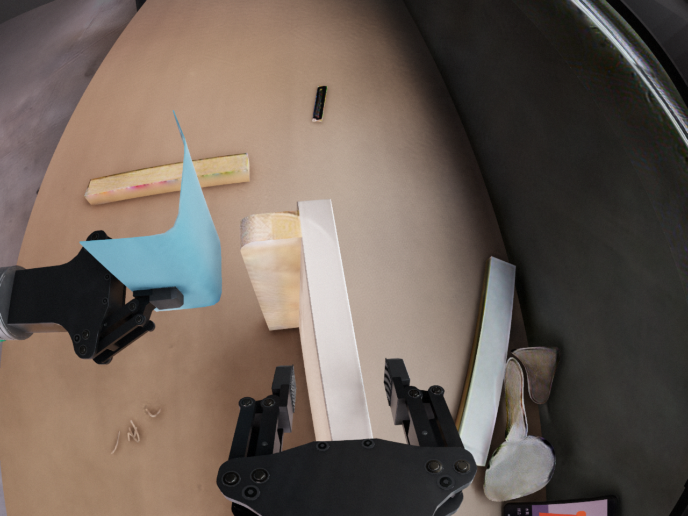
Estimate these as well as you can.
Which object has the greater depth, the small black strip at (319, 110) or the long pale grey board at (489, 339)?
The small black strip
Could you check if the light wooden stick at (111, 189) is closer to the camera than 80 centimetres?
Yes
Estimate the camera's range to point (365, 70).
63.7 centimetres
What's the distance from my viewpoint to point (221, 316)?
40.5 centimetres
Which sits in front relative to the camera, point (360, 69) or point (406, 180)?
Point (406, 180)
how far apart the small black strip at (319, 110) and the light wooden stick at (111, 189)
36.8 centimetres
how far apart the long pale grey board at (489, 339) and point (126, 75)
84.8 centimetres
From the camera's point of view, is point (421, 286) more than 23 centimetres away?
Yes
